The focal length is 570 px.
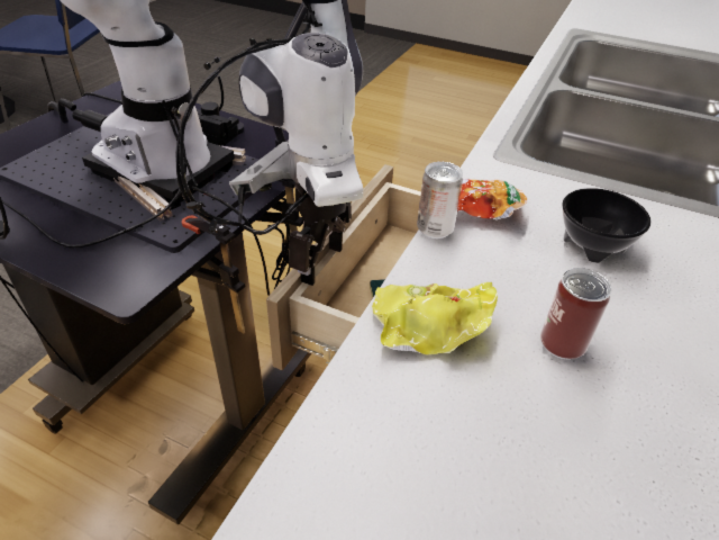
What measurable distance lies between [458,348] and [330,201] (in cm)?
24.2

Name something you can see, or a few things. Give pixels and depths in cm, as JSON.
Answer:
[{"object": "yellow chip bag", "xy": [412, 308], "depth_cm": 68.7}, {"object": "orange snack bag", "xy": [472, 192], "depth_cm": 88.1}, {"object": "black bowl", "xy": [592, 231], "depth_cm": 78.8}, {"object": "red soda can", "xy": [581, 302], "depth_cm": 62.6}, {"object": "silver soda can", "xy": [438, 189], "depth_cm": 80.0}]

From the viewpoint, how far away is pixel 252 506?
1.770 ft

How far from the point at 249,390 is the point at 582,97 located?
41.72 inches

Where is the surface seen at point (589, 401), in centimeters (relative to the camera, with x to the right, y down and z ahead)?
(26.2, 14.9, 64.6)

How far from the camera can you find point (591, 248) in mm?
816

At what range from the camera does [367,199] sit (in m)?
1.030

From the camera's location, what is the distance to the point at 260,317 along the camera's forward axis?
6.244 ft

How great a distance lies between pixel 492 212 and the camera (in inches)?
34.70

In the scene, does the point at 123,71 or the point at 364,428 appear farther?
the point at 123,71

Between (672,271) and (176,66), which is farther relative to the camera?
(176,66)

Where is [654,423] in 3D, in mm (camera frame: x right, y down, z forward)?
(326, 170, 627)

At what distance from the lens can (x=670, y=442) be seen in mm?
609

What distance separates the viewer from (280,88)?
0.700 metres

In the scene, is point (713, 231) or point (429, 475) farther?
point (713, 231)

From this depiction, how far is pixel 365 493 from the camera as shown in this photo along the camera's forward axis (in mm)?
554

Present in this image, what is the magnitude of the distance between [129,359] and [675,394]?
1.387 meters

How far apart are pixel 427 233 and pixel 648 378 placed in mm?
353
